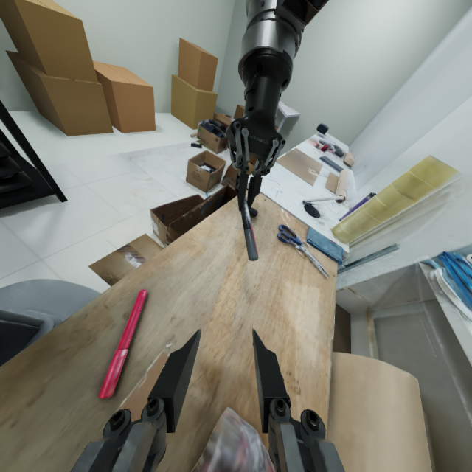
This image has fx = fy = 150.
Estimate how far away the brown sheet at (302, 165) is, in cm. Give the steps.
Actual size ≈ 27.7 cm
Edges: (285, 154), (317, 175)
Size in the image = √((317 - 285)² + (175 - 154)²) = 38 px
Depth = focal length × actual size / size in the image = 150 × 27.7 / 38 = 109.3 cm
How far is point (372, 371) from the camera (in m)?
0.276
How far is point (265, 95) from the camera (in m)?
0.194
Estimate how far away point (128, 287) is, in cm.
27.4
